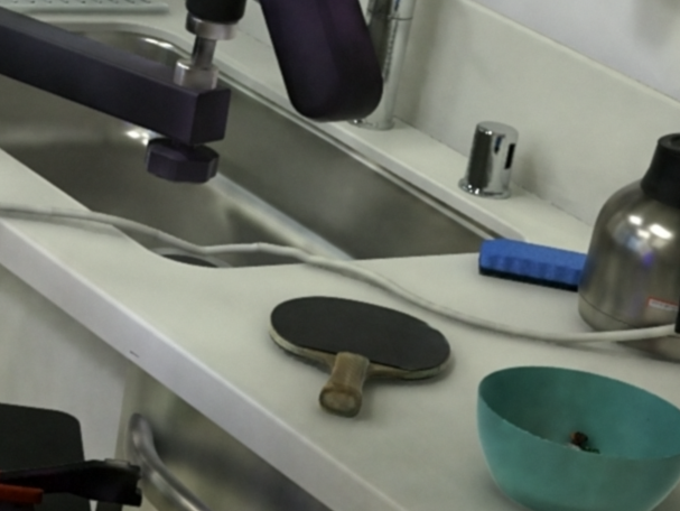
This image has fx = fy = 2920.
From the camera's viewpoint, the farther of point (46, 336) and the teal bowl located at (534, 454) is point (46, 336).
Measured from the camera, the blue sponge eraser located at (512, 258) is 2.66 meters away.
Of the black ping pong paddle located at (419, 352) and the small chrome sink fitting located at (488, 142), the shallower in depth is the black ping pong paddle.
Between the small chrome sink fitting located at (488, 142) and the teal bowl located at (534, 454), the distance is 0.80 meters.
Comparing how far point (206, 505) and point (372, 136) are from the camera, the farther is point (372, 136).
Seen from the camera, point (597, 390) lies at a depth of 2.28 meters.
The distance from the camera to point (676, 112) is 2.77 meters.
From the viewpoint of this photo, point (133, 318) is 2.40 meters away.
